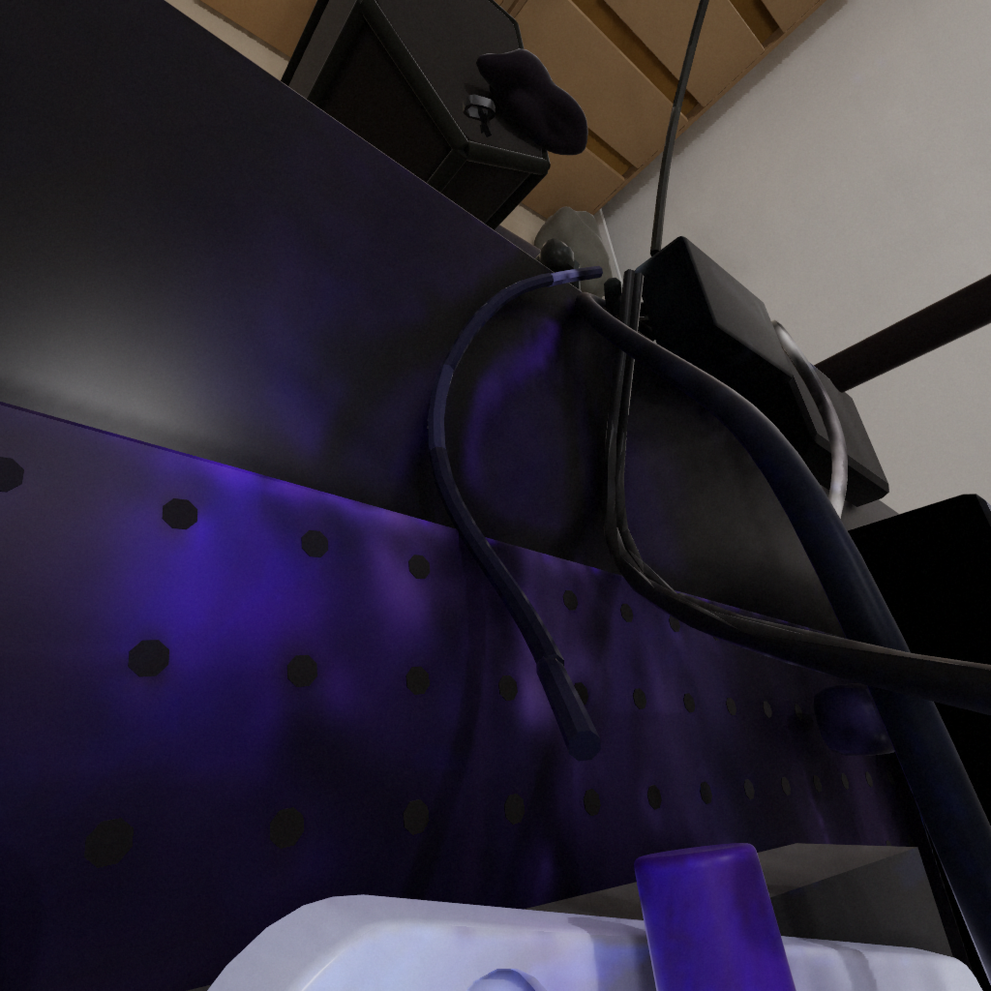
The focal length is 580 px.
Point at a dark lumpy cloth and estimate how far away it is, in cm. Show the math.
Location: (511, 89)
Edges: (493, 53), (580, 153)
Apparent size = √((580 − 493)² + (153 − 53)²) = 133 px
True size ≈ 25.1 cm
Distance from the camera = focal length × true size / apparent size = 580 × 25.1 / 133 = 109.5 cm
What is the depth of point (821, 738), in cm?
22.9
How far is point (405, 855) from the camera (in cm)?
10.6
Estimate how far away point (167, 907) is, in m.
0.082
